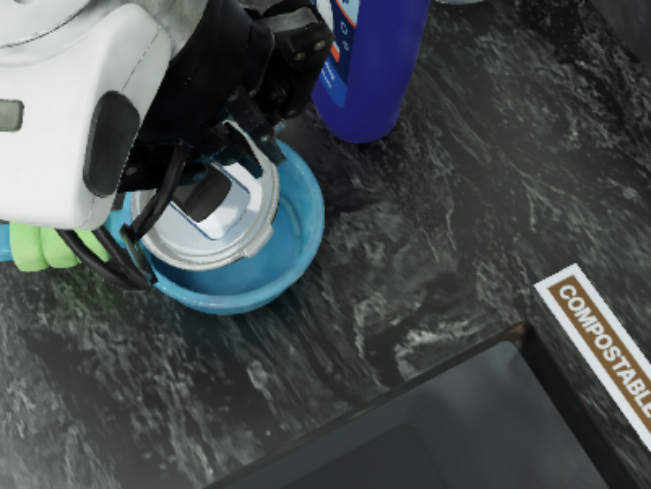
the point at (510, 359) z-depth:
843 mm
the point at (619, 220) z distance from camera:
539 mm
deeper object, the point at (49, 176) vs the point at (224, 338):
The point at (224, 338)
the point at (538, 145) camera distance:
559 mm
